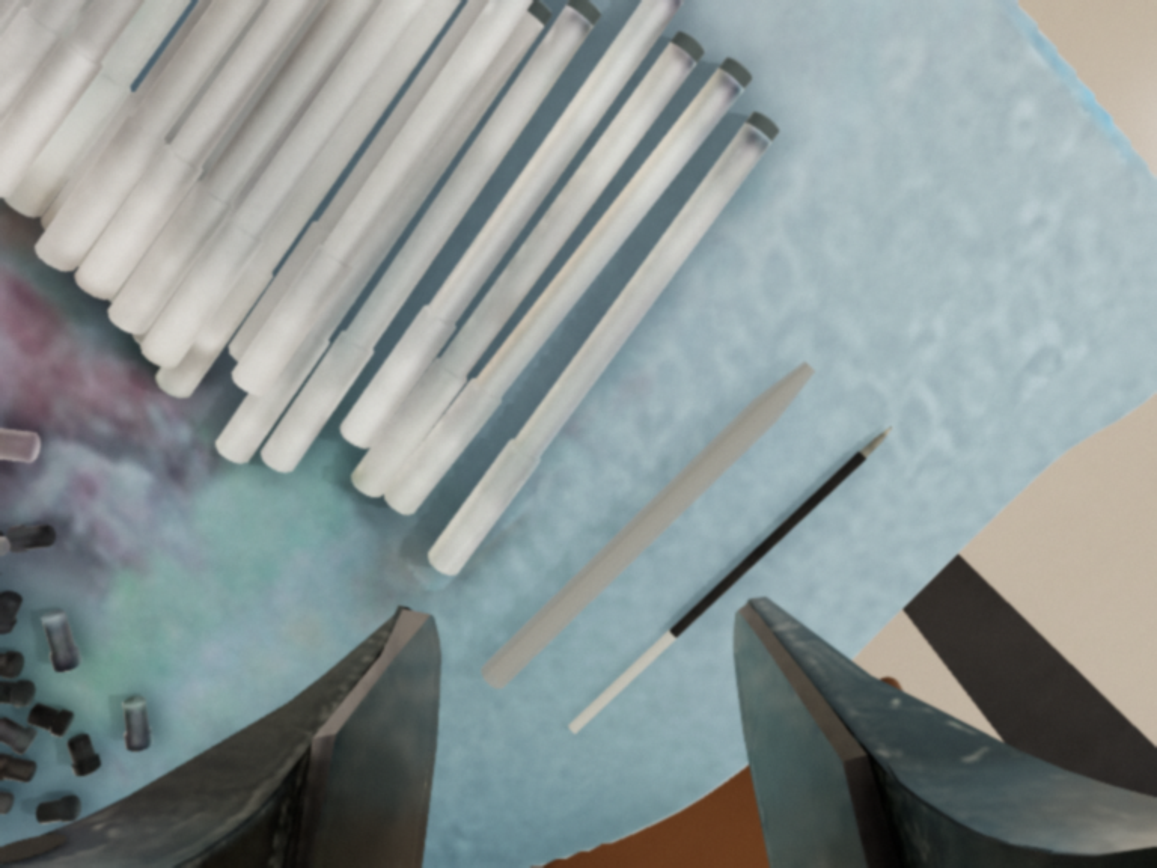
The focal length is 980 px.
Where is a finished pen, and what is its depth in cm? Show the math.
Position in the image: (479, 514)
Opposite edges: (438, 569), (768, 116)
Apparent size = √((768 - 438)² + (569 - 116)²) = 560 px
True size ≈ 14.8 cm
Distance from the camera = focal length · true size / apparent size = 980 · 14.8 / 560 = 25.9 cm
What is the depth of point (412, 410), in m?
0.263
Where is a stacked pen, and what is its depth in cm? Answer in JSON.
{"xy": [67, 64], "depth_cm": 23.3}
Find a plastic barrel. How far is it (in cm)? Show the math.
Position in the image: (674, 493)
Opposite edges: (488, 682), (809, 366)
Apparent size = √((809 - 488)² + (682 - 366)²) = 450 px
True size ≈ 12.7 cm
Distance from the camera = focal length · true size / apparent size = 980 · 12.7 / 450 = 27.7 cm
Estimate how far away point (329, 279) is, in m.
0.247
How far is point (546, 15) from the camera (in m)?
0.241
